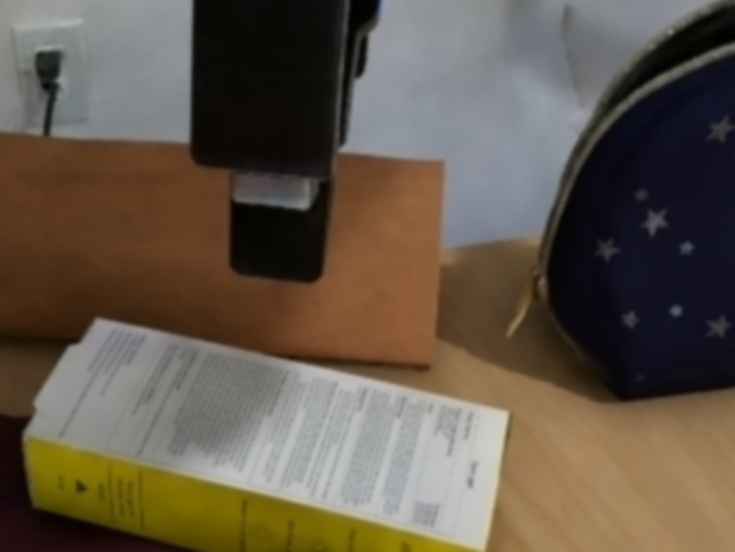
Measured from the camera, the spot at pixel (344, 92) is 24.9 centimeters away.
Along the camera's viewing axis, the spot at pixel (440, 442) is 35.7 centimeters out.
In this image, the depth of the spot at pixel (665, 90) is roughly 37.4 centimeters.
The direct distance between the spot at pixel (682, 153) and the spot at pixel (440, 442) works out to 11.5 centimeters.
